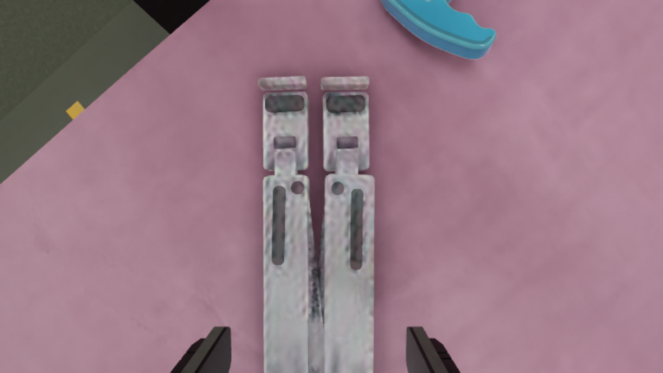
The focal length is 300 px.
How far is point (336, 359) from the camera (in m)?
0.178
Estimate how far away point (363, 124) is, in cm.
18.2
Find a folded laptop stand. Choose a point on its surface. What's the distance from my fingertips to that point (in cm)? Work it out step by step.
Where the fingertips would meet: at (319, 337), depth ≈ 15.2 cm
Folded laptop stand: at (300, 318), depth ≈ 17.7 cm
Ahead = object depth - fingertip depth = 17.7 - 15.2 = 2.5 cm
Right of the fingertips ≈ -1.2 cm
Down from the fingertips ≈ 0.1 cm
Distance = √(ahead² + right² + down²) = √(2.5² + (-1.2)² + 0.1²) = 2.8 cm
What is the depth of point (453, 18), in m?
0.167
